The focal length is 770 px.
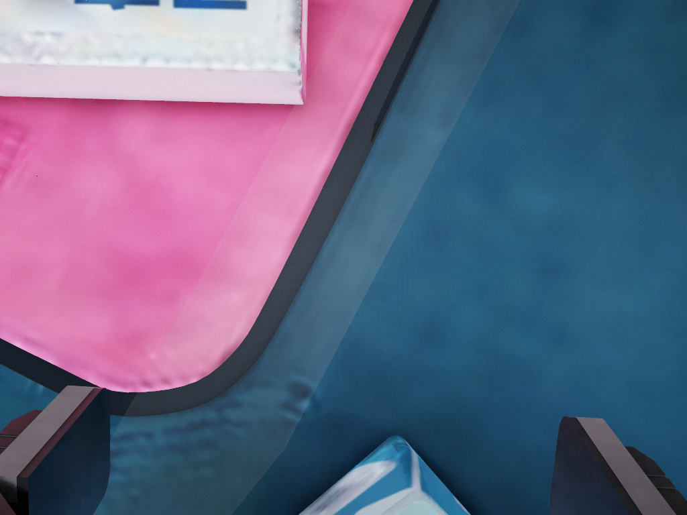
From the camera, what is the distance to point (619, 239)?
0.261 m

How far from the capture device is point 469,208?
26.2 cm

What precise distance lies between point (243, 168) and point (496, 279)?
93mm

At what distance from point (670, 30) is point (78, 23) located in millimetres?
196

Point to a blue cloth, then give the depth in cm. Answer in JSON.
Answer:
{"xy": [198, 391], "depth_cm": 25.0}

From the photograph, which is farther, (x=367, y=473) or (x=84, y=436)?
(x=367, y=473)

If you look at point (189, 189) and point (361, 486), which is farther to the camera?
point (189, 189)

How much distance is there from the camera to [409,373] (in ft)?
0.842

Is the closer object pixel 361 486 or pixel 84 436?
pixel 84 436

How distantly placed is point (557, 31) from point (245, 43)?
0.371 feet

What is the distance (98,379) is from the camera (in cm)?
25.2

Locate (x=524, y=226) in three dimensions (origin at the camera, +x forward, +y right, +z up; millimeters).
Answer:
(261, 61, 10)

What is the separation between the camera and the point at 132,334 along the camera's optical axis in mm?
254

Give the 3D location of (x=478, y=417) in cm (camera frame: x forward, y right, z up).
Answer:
(25.5, 4.4, -5.3)

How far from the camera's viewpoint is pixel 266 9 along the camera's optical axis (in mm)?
225

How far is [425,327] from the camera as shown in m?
0.258

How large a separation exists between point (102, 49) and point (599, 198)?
0.545 ft

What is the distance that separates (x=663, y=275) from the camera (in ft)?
0.853
